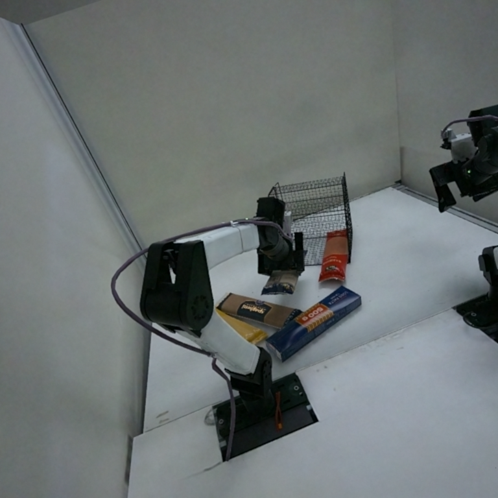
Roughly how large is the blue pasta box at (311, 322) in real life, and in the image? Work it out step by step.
True span ≈ 27.9 cm
Endpoints: (272, 352), (354, 291)
Span in pixels = √((354 - 272)² + (352 - 291)²) = 102 px
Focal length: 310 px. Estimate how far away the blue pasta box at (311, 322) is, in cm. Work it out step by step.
Depth = focal length × true span / span in pixels = 310 × 27.9 / 102 = 84.8 cm
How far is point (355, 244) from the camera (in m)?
1.098
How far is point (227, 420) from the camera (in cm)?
66.8
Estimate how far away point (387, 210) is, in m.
1.226
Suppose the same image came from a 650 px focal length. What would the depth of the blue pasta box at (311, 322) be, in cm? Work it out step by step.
Depth = focal length × true span / span in pixels = 650 × 27.9 / 102 = 177.8 cm
